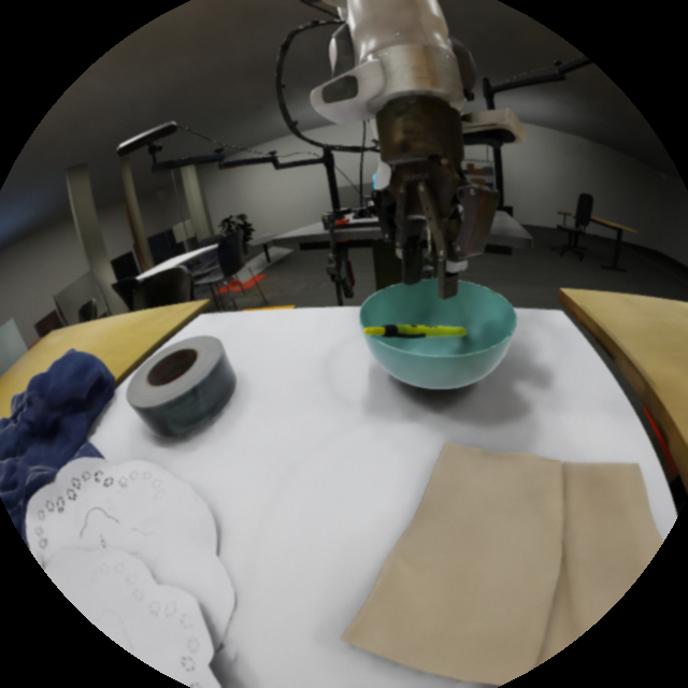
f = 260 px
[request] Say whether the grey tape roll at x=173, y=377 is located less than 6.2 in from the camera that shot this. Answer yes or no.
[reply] No
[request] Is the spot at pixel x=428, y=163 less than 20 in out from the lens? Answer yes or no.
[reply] Yes
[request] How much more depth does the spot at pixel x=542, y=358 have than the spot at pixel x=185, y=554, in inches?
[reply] ~5.1 in
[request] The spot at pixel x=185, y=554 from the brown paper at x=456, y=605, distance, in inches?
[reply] ~7.5 in
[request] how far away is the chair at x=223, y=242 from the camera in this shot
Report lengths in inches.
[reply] ~70.2 in
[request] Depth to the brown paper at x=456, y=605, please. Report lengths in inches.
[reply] ~3.2 in
